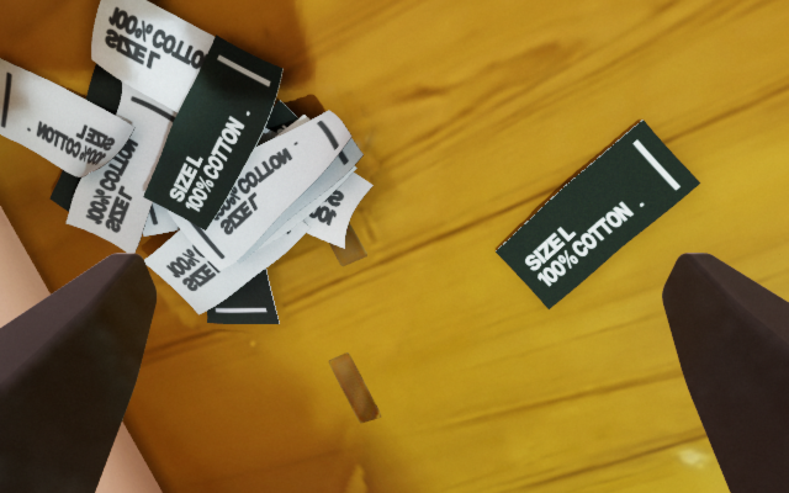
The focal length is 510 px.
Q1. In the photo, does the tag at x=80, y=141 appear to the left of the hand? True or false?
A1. true

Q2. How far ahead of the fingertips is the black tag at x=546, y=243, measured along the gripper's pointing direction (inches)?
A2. 5.2

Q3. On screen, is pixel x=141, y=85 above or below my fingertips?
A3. above

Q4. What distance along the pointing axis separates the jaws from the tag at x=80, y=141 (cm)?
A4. 19.0

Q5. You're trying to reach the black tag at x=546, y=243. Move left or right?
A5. right

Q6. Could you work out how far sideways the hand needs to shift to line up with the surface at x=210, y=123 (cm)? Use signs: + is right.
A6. -9.4

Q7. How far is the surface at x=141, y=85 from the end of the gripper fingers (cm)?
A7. 23.8

